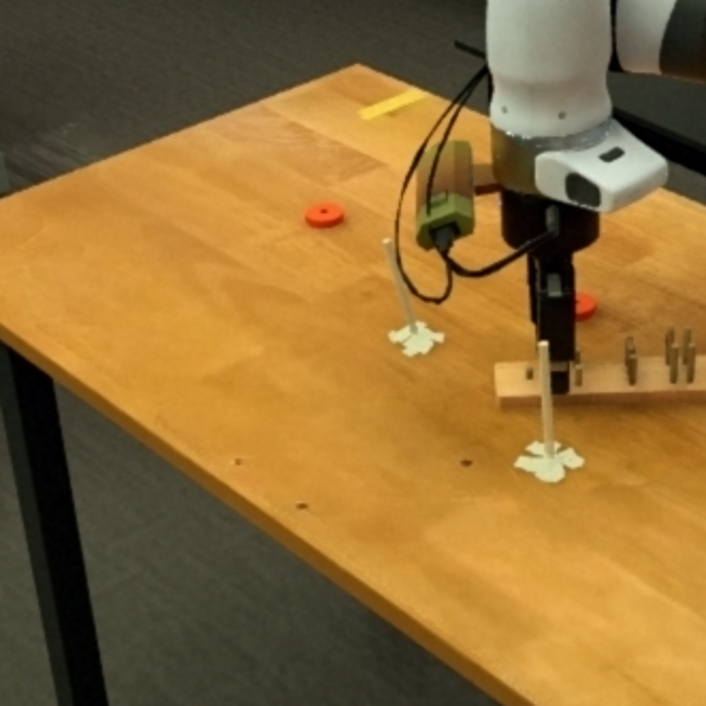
Is the wooden peg board @ (664, 380) nearer to the camera than the point at (9, 282), or the other way round?
A. the point at (9, 282)
B. the wooden peg board @ (664, 380)
B. the wooden peg board @ (664, 380)

depth of the point at (485, 169)
A. 89 cm
B. 223 cm
C. 140 cm
D. 353 cm
C. 140 cm

Say the depth of the point at (504, 421).
A. 465 cm
B. 145 cm
C. 260 cm
D. 81 cm
B. 145 cm

What's the depth of the point at (355, 291) in this frame?
A. 81 cm
B. 165 cm
C. 338 cm
B. 165 cm

The point at (13, 222) or the point at (22, 617), which one's closer?
A. the point at (13, 222)
B. the point at (22, 617)
A. the point at (13, 222)

Depth to the point at (286, 378), please.
A. 34 cm
B. 72 cm
C. 153 cm
D. 322 cm
C. 153 cm

Find the distance between the wooden peg board @ (664, 380) and the point at (22, 617).
A. 116 cm
B. 200 cm
C. 345 cm
A. 116 cm

The point at (13, 222) to the point at (485, 169), how far?
A. 107 cm
B. 59 cm
B. 59 cm

